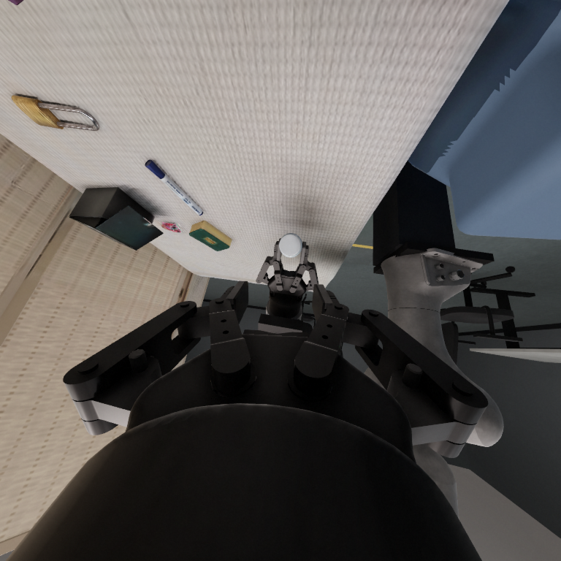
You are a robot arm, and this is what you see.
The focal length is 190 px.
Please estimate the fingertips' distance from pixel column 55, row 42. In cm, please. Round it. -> Pixel column 55, row 42 is 38 cm away.
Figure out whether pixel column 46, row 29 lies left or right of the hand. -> Going by the photo, left.
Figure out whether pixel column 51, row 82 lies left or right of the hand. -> My answer: left.
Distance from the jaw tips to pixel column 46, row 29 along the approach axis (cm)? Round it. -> It's 13 cm.
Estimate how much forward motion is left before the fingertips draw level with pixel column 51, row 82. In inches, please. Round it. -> Estimated 7 in.
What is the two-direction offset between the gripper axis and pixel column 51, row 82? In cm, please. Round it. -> It's 31 cm to the left and 23 cm up in the gripper's frame.
